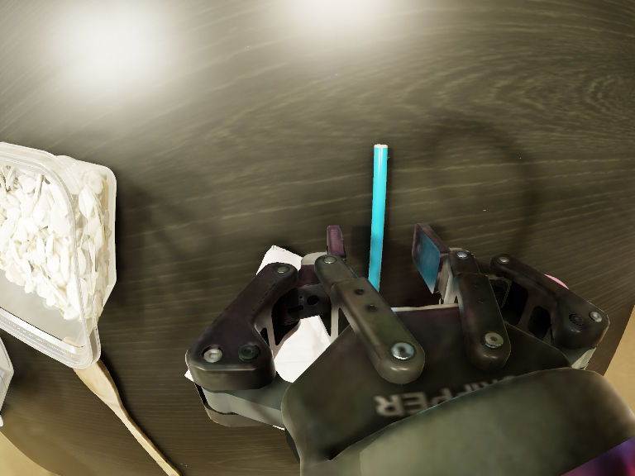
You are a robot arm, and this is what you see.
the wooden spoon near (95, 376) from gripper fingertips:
0.290 m.
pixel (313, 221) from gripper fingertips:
0.039 m.
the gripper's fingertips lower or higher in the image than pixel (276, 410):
Higher.
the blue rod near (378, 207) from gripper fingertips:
0.019 m.
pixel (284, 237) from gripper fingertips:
0.055 m.
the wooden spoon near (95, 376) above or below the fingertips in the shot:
Below.
